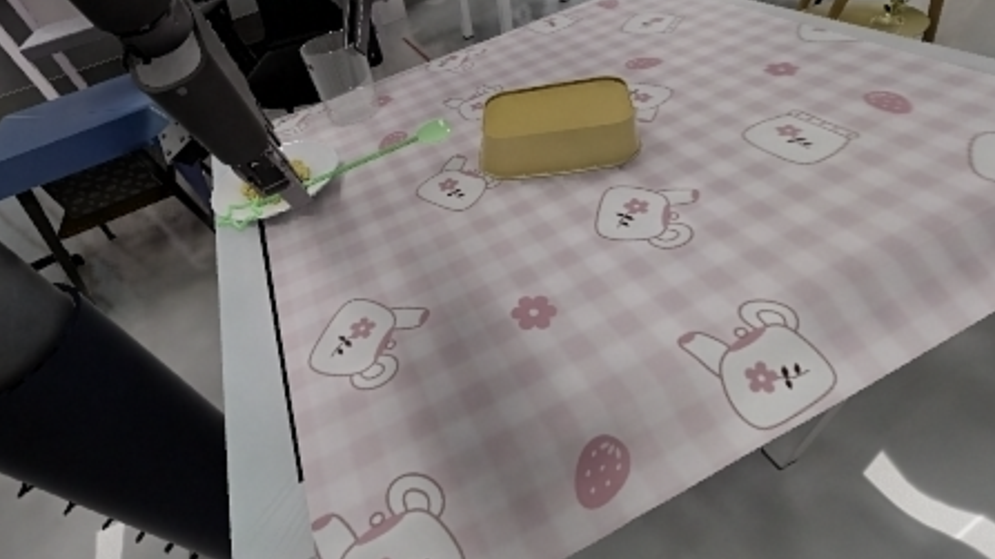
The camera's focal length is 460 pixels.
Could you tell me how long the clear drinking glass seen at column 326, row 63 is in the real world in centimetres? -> The span of the clear drinking glass seen at column 326, row 63 along its longest direction is 12.3 cm.
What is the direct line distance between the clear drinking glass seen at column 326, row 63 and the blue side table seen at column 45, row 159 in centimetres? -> The Euclidean distance from the clear drinking glass seen at column 326, row 63 to the blue side table seen at column 45, row 159 measures 132.1 cm.
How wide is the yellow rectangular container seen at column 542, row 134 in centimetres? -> The yellow rectangular container seen at column 542, row 134 measures 14.8 cm across.
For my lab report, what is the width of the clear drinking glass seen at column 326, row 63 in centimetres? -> The real width of the clear drinking glass seen at column 326, row 63 is roughly 7.8 cm.
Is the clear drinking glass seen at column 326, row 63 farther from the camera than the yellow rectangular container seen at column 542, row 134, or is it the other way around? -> Given the clear drinking glass seen at column 326, row 63 and the yellow rectangular container seen at column 542, row 134, the farther one from the lens is the clear drinking glass.
